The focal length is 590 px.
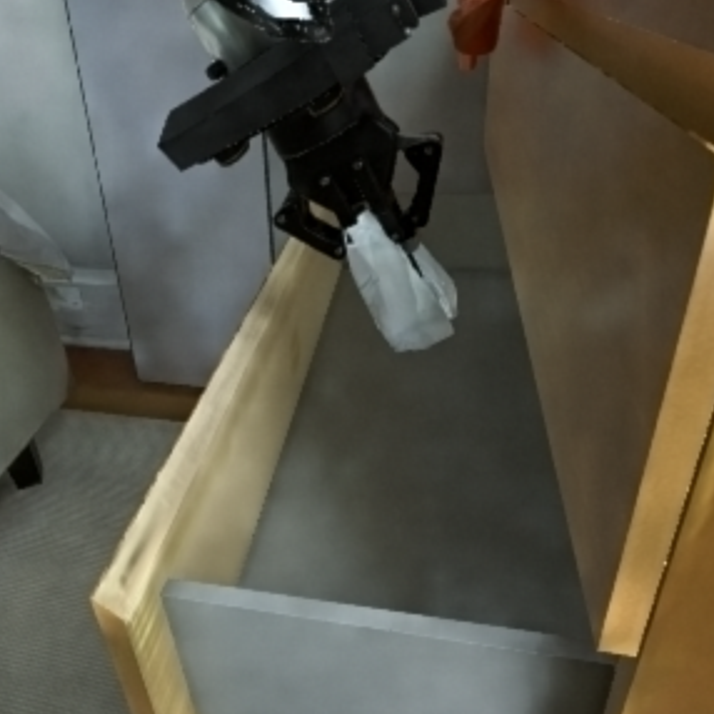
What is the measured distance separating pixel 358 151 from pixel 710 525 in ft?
0.90

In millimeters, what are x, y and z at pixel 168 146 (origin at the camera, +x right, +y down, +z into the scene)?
(-105, -117, 300)

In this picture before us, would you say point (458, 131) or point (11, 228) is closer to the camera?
point (11, 228)

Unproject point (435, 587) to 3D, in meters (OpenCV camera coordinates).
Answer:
(0.060, 0.188, 0.519)

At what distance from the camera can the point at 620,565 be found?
24.4cm

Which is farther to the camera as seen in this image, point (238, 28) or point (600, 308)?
point (238, 28)

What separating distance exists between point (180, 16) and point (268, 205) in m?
0.34

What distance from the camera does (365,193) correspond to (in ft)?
1.27

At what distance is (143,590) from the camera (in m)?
0.34

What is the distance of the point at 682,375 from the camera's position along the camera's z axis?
0.20 meters

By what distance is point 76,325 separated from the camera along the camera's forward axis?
1390mm

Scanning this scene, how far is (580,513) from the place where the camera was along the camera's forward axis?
0.988 feet

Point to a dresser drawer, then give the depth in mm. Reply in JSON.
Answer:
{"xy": [640, 385], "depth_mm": 221}

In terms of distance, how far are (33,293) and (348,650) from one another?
0.76 m

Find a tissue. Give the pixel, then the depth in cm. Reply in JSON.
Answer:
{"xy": [375, 255], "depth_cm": 40.4}

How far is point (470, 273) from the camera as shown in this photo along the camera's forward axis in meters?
0.99

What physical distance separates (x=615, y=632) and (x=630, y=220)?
0.17 meters

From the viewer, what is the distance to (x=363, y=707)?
39.6cm
